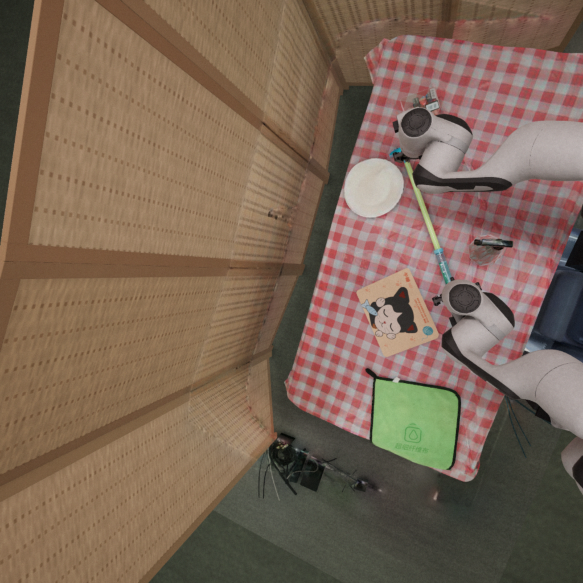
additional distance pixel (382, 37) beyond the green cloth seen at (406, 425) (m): 0.24
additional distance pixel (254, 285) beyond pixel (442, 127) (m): 0.72
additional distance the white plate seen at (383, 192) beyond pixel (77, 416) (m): 0.41
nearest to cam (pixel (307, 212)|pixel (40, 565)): pixel (40, 565)
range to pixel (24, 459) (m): 0.86
